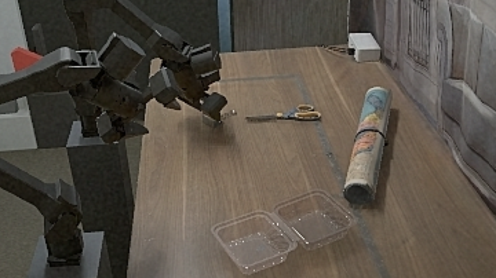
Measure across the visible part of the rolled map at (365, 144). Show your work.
True size ≈ 6.4 cm
Opposite edges: (354, 142), (382, 149)
Apparent size = √((382 - 354)² + (149 - 142)²) = 29 px
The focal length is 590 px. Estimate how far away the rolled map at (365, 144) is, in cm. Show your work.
Depth = focal length × true size / apparent size = 590 × 6.4 / 29 = 130.2 cm
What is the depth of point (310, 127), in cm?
156.9
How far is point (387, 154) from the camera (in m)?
1.427
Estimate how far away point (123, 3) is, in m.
1.430
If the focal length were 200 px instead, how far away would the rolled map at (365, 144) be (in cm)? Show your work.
Depth = focal length × true size / apparent size = 200 × 6.4 / 29 = 44.1 cm
